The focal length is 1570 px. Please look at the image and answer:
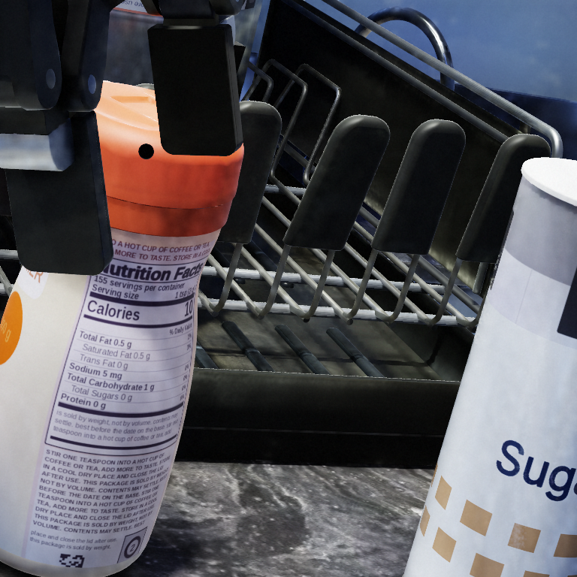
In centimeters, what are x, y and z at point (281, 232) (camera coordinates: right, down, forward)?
(-0.5, -3.6, 99.6)

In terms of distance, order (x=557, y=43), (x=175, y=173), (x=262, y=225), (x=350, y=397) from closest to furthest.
(x=175, y=173), (x=350, y=397), (x=262, y=225), (x=557, y=43)

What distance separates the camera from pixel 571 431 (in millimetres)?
569

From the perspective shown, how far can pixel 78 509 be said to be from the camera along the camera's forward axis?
0.559 m

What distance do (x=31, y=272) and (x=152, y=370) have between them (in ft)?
0.179

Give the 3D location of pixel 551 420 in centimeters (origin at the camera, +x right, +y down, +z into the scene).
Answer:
(9.5, 4.8, 56.8)

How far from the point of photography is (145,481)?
0.569m

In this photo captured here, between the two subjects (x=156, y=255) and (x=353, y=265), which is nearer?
(x=156, y=255)

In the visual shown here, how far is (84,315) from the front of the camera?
1.768ft

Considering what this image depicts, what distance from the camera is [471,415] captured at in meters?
0.590

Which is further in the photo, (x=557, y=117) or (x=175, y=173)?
(x=557, y=117)

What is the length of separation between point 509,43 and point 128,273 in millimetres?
736

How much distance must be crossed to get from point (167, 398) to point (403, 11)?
0.517 meters

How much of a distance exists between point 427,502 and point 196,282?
0.444ft

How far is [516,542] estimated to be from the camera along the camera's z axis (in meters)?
0.584

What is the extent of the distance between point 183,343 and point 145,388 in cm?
2.2

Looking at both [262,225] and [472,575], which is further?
[262,225]

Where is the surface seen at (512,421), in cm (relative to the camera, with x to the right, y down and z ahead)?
(8.2, 4.9, 57.5)

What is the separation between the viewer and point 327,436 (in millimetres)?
723

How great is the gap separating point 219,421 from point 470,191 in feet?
0.637

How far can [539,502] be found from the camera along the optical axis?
1.897ft

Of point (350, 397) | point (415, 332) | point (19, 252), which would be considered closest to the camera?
point (19, 252)

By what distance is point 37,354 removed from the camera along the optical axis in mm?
545
